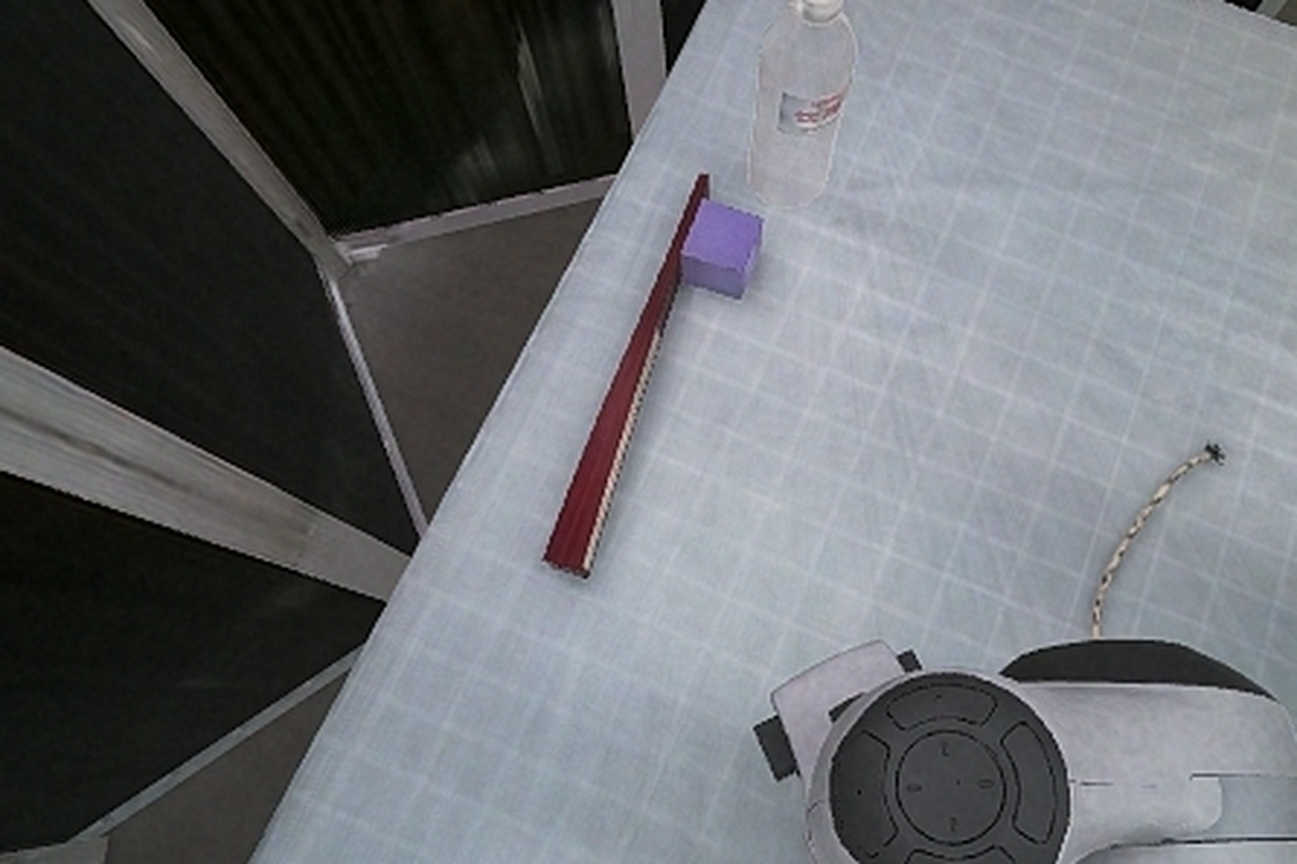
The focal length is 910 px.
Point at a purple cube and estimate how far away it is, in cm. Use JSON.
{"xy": [722, 234], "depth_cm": 69.9}
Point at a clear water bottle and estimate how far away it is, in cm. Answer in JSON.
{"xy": [786, 155], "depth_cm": 68.2}
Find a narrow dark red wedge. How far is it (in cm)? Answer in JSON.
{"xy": [588, 487], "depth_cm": 64.8}
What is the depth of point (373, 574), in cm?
110.7
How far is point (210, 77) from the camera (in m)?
1.10
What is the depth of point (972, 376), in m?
0.73
